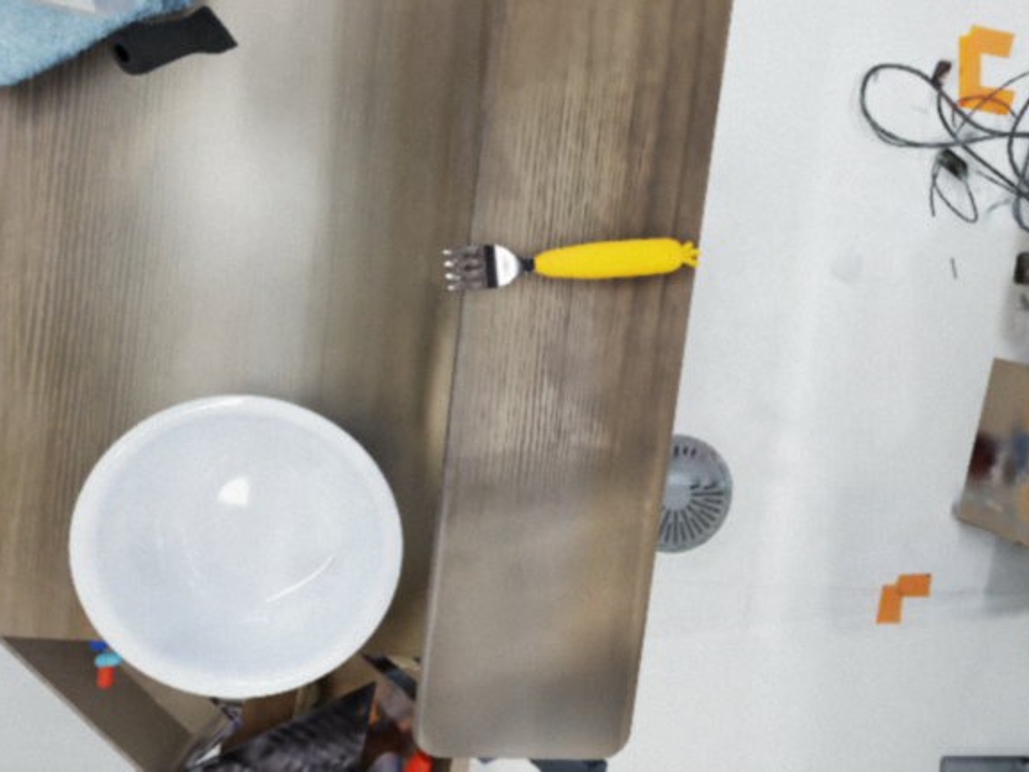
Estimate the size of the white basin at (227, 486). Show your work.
Actual size ≈ 20.9 cm
Opposite edges: (235, 395), (235, 698)
Apparent size = 698 - 395 = 303 px
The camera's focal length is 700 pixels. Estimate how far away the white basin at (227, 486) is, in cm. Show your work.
Depth = focal length · actual size / apparent size = 700 · 20.9 / 303 = 48.3 cm
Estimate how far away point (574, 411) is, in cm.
43.6
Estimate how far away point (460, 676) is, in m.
0.441
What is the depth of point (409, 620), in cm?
56.2
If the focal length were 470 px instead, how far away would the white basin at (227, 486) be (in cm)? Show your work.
Depth = focal length · actual size / apparent size = 470 · 20.9 / 303 = 32.4 cm
